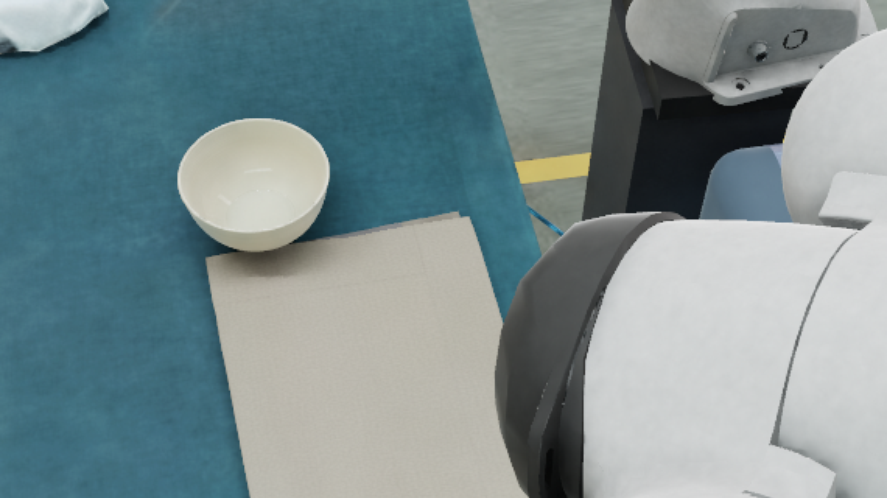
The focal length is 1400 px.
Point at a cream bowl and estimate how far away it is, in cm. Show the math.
Pixel: (255, 185)
Edges: (180, 165), (323, 201)
Span in the image = √((323 - 180)² + (201 - 165)²) = 147 px
True span ≈ 11.9 cm
Distance from the camera = focal length × true span / span in the image = 1400 × 11.9 / 147 = 113.3 cm
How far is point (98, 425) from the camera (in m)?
1.014
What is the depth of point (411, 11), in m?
1.283
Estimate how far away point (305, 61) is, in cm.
124.0
